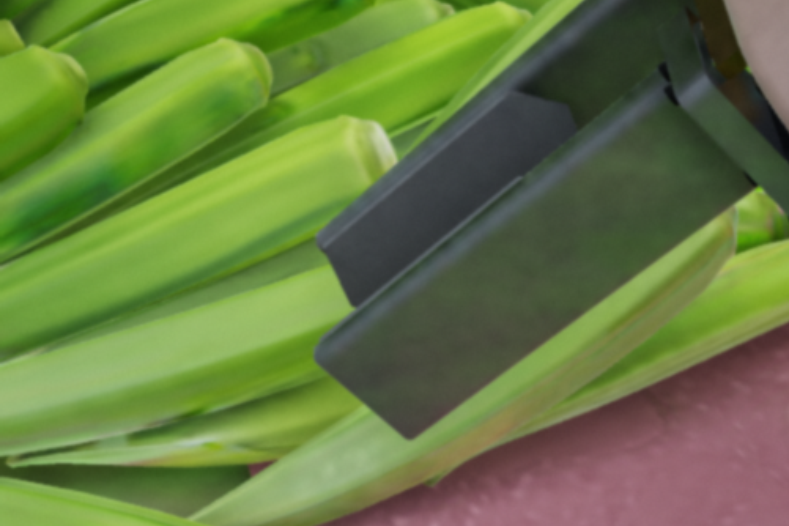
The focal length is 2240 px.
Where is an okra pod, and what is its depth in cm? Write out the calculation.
Position in the image: (208, 96)
Edge pixels: (99, 104), (146, 181)
Apparent size = √((146 − 99)² + (181 − 104)²) = 90 px
Actual size ≈ 2.2 cm
Distance = focal length × actual size / apparent size = 2240 × 2.2 / 90 = 54.8 cm
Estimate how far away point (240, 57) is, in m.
0.53
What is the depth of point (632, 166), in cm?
37.7
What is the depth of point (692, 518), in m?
0.51
